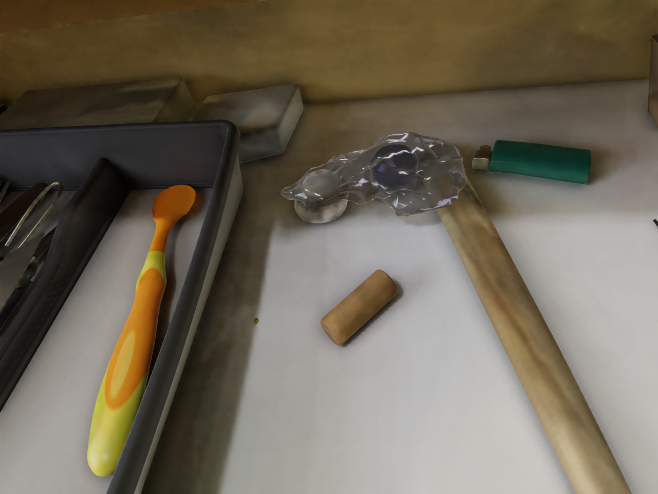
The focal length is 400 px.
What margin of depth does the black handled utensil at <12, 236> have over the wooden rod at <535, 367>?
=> approximately 0.096m
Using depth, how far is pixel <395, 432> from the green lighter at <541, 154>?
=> approximately 0.188m
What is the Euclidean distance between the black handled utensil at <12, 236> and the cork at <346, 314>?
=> approximately 0.230m
